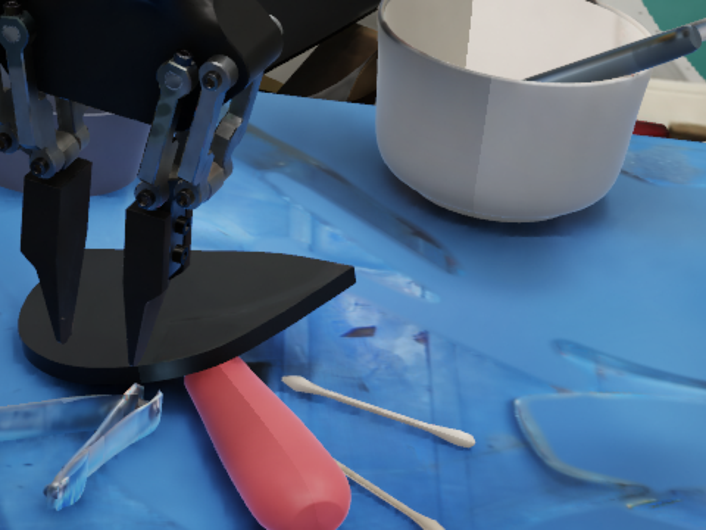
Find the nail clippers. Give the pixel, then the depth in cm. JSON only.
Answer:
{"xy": [111, 436], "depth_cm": 98.9}

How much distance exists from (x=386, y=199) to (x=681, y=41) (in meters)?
0.134

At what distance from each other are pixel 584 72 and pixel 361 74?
1.634 feet

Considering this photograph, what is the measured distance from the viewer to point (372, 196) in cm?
120.5

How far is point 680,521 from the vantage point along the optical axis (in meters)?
1.007

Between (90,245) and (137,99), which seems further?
(90,245)

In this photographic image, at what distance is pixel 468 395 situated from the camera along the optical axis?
106.7 cm

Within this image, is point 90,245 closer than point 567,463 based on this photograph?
No

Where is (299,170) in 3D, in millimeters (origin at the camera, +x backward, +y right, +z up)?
(-1219, -21, 37)

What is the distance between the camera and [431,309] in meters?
1.123

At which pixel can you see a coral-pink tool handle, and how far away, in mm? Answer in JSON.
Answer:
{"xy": [294, 468], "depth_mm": 956}

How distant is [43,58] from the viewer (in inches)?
35.61

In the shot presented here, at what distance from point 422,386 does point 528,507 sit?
0.268ft

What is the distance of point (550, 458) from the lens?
3.393 ft

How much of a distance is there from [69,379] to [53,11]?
0.173m

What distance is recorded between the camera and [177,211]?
92.3 cm

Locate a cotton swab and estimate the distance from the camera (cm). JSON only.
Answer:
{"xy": [409, 513], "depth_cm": 98.4}

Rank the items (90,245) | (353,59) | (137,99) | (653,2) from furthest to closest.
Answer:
(353,59)
(653,2)
(90,245)
(137,99)

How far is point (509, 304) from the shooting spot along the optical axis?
1136 mm

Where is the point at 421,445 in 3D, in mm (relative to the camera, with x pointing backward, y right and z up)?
(-1030, 23, -59)
